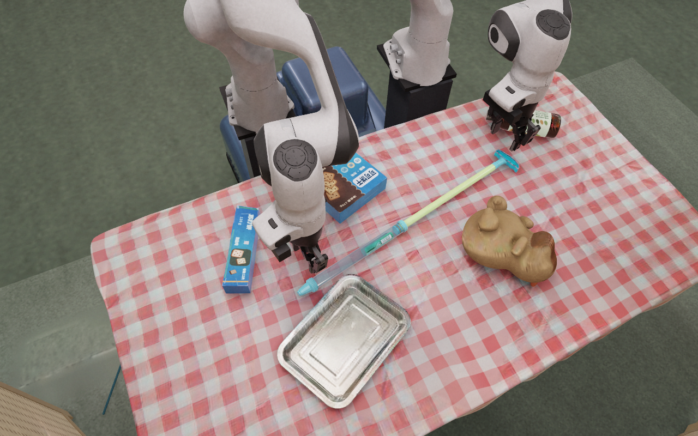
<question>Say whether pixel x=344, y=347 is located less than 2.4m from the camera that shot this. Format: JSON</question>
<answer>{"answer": true}</answer>
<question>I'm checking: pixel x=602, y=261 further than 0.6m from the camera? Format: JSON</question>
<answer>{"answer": true}</answer>
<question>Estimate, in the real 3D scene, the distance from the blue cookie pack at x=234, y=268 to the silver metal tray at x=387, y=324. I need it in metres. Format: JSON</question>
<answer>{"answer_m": 0.360}</answer>
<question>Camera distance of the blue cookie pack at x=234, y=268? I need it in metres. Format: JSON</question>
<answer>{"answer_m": 1.128}</answer>
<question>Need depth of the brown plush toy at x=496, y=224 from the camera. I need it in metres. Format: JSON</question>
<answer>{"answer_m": 1.088}</answer>
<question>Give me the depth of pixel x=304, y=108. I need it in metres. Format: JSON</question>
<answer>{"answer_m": 1.440}</answer>
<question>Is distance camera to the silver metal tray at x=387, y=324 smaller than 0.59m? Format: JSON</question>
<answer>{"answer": false}</answer>
